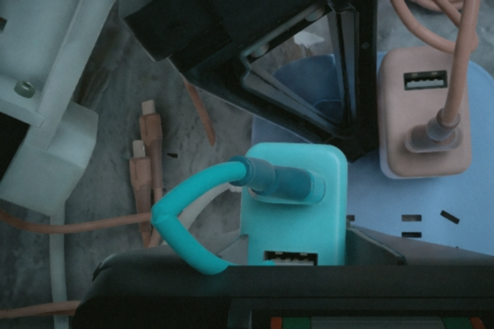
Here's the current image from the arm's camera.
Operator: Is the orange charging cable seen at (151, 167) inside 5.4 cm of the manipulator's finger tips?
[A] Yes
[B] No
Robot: [B] No
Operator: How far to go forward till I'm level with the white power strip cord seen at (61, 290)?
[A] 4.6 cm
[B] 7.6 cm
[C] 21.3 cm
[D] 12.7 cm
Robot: [B] 7.6 cm
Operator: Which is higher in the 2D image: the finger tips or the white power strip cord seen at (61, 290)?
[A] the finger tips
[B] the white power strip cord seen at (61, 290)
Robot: [A] the finger tips
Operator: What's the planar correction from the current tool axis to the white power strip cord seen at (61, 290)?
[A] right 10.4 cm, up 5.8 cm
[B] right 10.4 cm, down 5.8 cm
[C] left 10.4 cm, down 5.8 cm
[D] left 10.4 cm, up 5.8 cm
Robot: [C] left 10.4 cm, down 5.8 cm
